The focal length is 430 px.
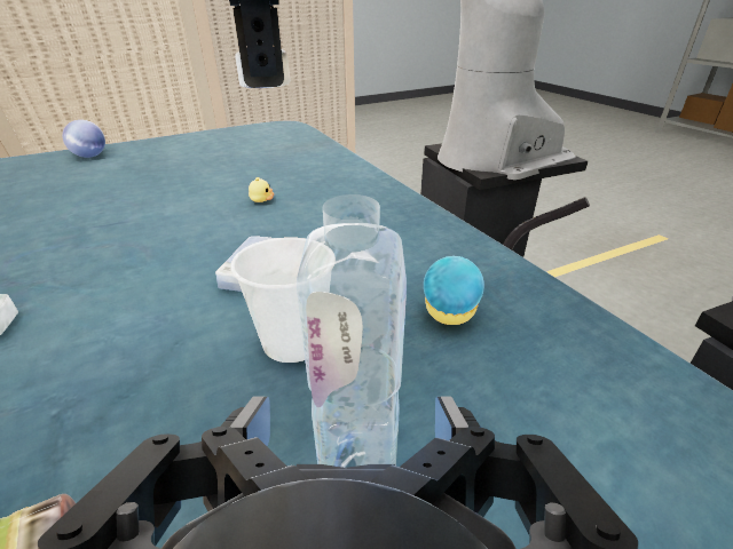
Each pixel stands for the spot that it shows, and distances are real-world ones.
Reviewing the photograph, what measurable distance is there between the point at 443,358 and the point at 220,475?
24.2 centimetres

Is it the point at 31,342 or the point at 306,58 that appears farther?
the point at 306,58

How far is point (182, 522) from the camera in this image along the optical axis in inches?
9.65

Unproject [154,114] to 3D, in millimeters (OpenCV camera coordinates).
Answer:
(-599, -451, 1226)

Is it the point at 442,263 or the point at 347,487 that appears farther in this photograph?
the point at 442,263

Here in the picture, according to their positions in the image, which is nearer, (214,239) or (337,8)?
(214,239)

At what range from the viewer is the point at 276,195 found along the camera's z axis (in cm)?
62.2

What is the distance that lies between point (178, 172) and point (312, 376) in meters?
0.604

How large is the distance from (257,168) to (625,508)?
64.4cm

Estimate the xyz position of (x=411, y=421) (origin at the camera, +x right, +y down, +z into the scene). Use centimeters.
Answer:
(3.1, 10.2, 30.1)

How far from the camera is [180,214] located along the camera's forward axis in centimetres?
57.1

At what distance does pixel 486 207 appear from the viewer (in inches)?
26.86

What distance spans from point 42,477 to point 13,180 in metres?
0.600

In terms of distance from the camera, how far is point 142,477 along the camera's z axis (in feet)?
0.411

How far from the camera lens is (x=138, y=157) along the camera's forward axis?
0.760 meters

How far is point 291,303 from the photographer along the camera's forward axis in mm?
305

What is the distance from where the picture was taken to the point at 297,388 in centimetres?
32.6
